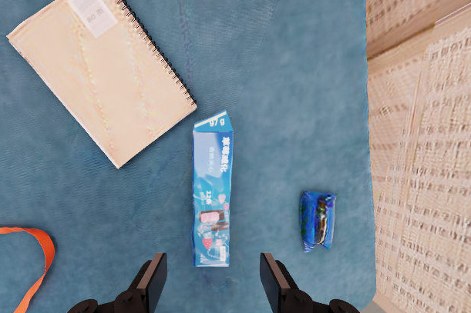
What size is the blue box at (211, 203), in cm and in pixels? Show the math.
Actual span ~ 22.1 cm
Opposite edges: (211, 266), (212, 114)
Apparent span = sqrt((212 - 211)**2 + (266 - 114)**2) = 152 px
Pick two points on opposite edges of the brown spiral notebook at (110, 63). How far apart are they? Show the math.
Actual span ~ 15.3 cm
Opposite edges: (61, 102), (149, 34)
Apparent span = sqrt((149 - 61)**2 + (102 - 34)**2) = 111 px
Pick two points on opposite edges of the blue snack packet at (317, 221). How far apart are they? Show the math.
Actual span ~ 9.1 cm
Opposite edges: (315, 246), (320, 193)
Apparent span = sqrt((320 - 315)**2 + (246 - 193)**2) = 53 px
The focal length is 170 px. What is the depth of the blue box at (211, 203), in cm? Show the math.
Depth = focal length * actual span / apparent span = 170 * 22.1 / 152 = 24.7 cm
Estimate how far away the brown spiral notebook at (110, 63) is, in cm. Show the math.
Depth = focal length * actual span / apparent span = 170 * 15.3 / 111 = 23.4 cm
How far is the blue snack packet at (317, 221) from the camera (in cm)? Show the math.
Depth = focal length * actual span / apparent span = 170 * 9.1 / 53 = 29.2 cm
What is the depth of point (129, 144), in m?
0.256
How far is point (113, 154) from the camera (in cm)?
25.6
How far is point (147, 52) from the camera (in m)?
0.243
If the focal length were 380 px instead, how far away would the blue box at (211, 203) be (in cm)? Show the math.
Depth = focal length * actual span / apparent span = 380 * 22.1 / 152 = 55.2 cm
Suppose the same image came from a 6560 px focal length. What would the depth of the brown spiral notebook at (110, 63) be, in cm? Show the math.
Depth = focal length * actual span / apparent span = 6560 * 15.3 / 111 = 904.2 cm
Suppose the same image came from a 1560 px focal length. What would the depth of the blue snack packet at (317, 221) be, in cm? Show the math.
Depth = focal length * actual span / apparent span = 1560 * 9.1 / 53 = 267.8 cm
